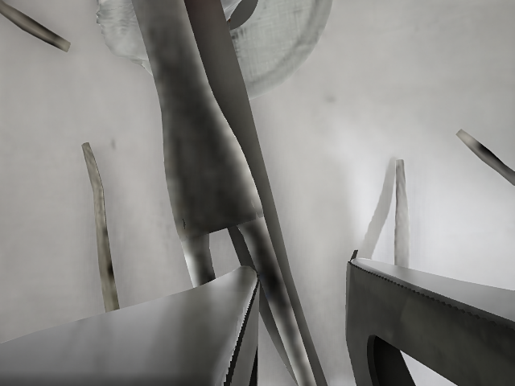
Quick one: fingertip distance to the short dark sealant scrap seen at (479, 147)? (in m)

about 0.06m

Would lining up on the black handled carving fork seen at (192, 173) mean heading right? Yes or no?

no

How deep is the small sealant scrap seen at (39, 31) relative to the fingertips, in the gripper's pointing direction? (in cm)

about 4cm

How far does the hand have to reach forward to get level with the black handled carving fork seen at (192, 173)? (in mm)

about 6mm

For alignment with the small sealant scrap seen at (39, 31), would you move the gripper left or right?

left

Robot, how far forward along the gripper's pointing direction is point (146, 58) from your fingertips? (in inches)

about 2in

